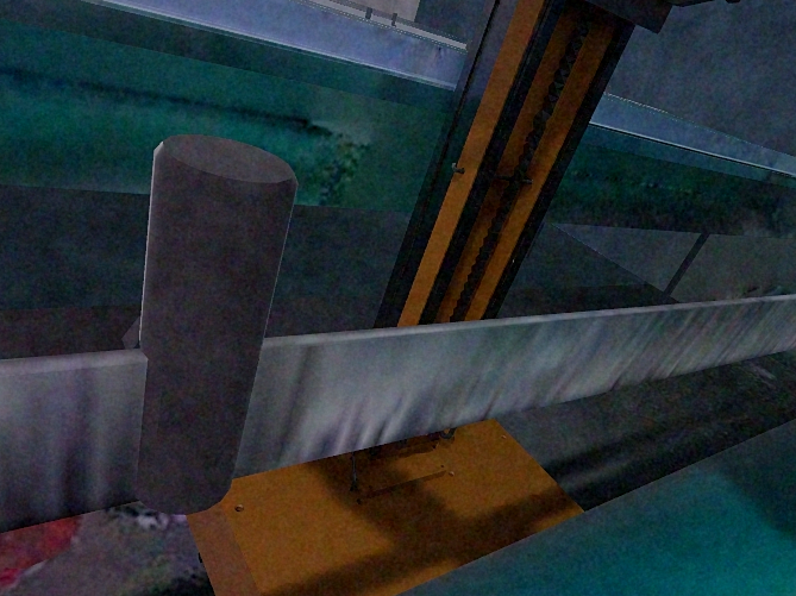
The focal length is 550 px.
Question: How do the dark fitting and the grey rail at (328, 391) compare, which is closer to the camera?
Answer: The dark fitting.

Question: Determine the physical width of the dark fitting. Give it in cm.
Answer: 1.9 cm.

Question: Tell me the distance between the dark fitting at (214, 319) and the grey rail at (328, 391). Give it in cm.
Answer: 4.1 cm.

